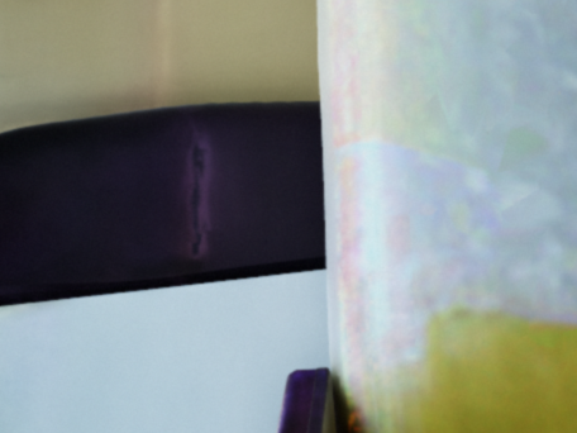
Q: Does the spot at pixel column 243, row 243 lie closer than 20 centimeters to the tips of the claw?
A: yes
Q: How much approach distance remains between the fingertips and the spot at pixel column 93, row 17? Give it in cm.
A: approximately 8.2 centimeters
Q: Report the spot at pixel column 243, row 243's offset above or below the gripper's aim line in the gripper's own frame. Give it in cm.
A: up by 1.2 centimeters
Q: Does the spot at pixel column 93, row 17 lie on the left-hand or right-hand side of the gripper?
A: left
